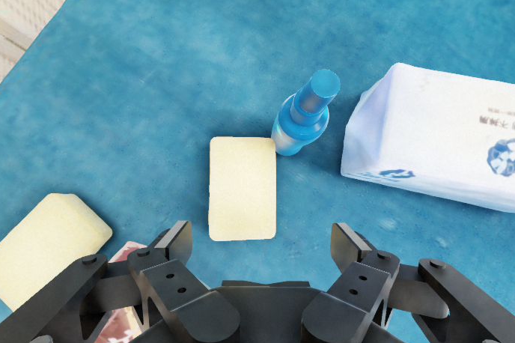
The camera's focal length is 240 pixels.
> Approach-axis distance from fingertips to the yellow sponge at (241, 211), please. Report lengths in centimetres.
9.5cm
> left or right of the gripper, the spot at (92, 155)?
Left
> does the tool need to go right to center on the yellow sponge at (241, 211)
Nope
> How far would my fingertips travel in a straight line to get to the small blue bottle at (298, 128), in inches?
3.3in
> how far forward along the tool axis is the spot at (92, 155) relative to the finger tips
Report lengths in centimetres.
14.0cm
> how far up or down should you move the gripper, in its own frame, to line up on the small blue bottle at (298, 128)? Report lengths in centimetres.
6.6cm up
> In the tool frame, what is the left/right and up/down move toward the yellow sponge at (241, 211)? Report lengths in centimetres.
1.9cm left, 1.8cm down
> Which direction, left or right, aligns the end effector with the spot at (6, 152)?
Left
